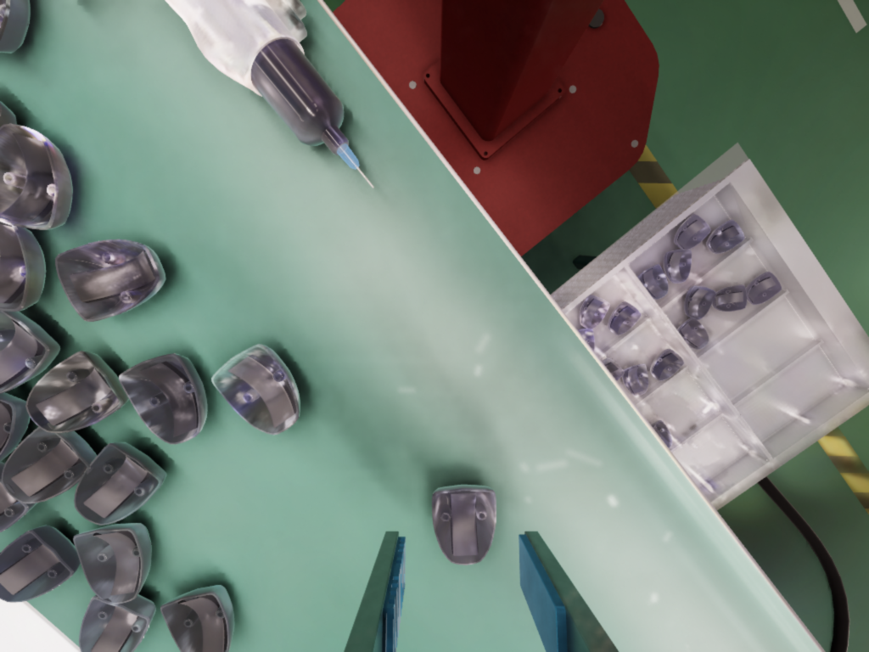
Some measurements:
**Question:** Determine if the end effector, advanced 450 millimetres along its pointing direction, would still be short of the translucent purple shell seen at <625, 316>. Reply YES or NO.
**Answer:** NO

**Question:** how far left-right is the dark plastic shell seen at <454, 519> relative to the hand
Give it in mm.
**Answer:** 1 millimetre left

**Question:** Gripper fingertips — closer to point <265, 626> or point <7, 400>?
**Answer:** Point <265, 626>

**Question:** Find the gripper displacement, left-right and up-down in the camera view, that aligns it with the translucent purple shell seen at <625, 316>. Give it in mm.
**Answer:** 255 millimetres right, then 153 millimetres up

**Question:** how far forward along the gripper's pointing direction is the dark plastic shell seen at <454, 519> relative to the finger tips
Give it in mm.
**Answer:** Approx. 43 millimetres

